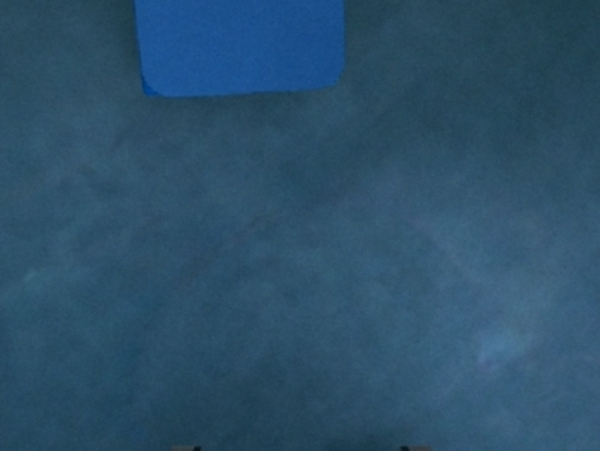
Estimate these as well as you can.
Looking through the camera, the point at (19, 200) is about 26.3 cm away.
Between the point at (313, 50) and the point at (390, 122), the one closer to the camera is the point at (313, 50).
The range from the camera to the point at (552, 327) is 31.9 cm.
From the lens, the point at (80, 32) is about 24.9 cm away.
The camera is separated from the point at (450, 424) by 32.6 cm.
The real-world distance between the point at (313, 50) and the point at (552, 327) is approximately 18.8 cm.
